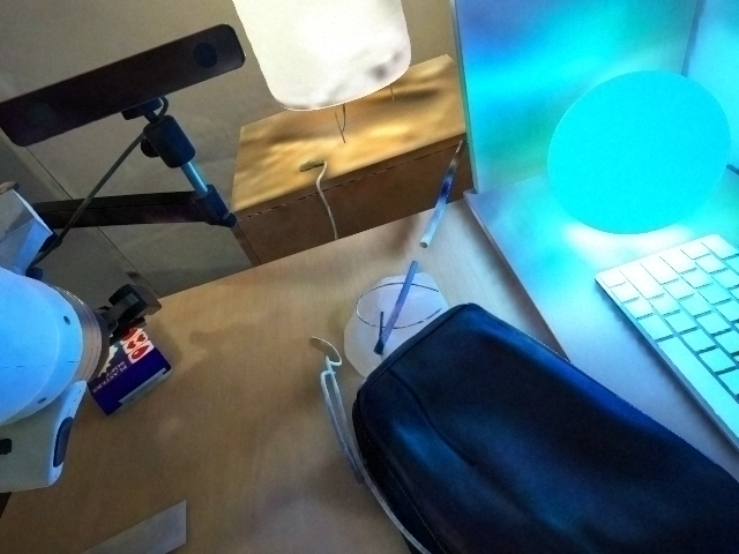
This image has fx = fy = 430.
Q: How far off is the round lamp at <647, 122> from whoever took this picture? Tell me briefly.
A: Maybe 338 millimetres.
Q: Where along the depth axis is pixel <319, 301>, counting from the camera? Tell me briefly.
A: That's 503 millimetres.
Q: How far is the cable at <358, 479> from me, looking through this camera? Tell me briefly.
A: I'd say 305 millimetres.
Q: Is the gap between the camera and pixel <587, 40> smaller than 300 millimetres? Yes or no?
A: no
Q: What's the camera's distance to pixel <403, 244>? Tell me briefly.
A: Its depth is about 534 millimetres.
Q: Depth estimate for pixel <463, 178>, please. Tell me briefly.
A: The camera is 836 millimetres from pixel <463, 178>.
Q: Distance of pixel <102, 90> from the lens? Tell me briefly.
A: Somewhere near 306 millimetres.
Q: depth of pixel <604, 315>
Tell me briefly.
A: I'd say 377 millimetres.
